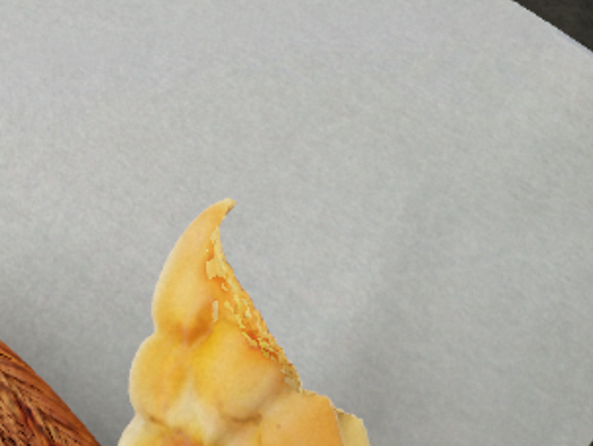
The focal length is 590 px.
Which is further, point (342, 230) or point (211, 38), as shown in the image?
point (211, 38)

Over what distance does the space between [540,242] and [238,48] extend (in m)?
0.20

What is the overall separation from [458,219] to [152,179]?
0.16 metres

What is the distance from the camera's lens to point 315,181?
0.981ft

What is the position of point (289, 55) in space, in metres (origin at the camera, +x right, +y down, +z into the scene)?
(-0.003, -0.097, 0.333)

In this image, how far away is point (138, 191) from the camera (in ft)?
0.92

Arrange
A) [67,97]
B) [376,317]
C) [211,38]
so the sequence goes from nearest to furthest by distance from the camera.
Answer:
[376,317] < [67,97] < [211,38]

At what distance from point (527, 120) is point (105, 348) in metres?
0.27

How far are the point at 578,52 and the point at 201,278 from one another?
0.36 metres

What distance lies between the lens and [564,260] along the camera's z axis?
12.05 inches

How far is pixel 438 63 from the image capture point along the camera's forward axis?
35.0 centimetres

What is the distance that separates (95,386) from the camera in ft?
0.78

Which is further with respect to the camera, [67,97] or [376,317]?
[67,97]

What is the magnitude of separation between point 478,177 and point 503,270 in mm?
54

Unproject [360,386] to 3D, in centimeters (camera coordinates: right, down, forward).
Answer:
(2.9, 7.3, 25.8)

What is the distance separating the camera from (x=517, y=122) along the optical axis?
0.34 meters

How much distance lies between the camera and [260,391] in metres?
0.13

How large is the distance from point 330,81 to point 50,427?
235 millimetres

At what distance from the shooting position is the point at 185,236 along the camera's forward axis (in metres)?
0.16

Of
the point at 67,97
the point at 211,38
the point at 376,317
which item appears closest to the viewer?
the point at 376,317

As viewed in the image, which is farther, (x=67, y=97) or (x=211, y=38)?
(x=211, y=38)

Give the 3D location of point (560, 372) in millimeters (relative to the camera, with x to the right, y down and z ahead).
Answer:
(138, 73, 277)

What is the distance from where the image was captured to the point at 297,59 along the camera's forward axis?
33.2 centimetres
